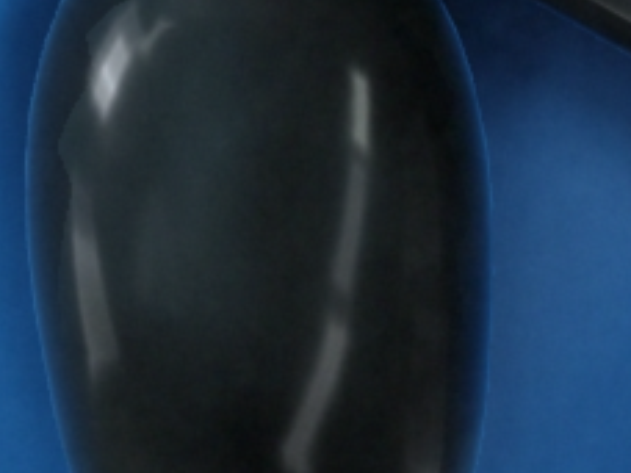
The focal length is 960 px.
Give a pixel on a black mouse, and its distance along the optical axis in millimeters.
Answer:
(242, 98), 93 millimeters

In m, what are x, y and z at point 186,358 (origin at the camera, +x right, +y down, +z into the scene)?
(-0.013, 0.013, 0.101)

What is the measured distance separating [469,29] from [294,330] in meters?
0.046

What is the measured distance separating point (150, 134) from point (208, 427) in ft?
0.110

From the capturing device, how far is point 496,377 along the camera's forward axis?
0.150m

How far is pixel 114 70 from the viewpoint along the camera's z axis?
0.309 ft

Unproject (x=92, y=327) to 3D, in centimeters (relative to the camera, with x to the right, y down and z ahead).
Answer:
(-2.4, 1.0, 10.4)

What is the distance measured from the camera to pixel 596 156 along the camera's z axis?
0.129 m

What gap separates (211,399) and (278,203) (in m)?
0.024

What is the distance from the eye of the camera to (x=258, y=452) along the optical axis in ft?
0.354

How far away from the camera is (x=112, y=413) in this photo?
0.109m

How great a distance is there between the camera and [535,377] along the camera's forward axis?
15.0cm

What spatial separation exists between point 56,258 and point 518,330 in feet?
0.239

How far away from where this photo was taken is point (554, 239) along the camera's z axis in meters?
0.136

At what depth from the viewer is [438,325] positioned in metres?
0.106
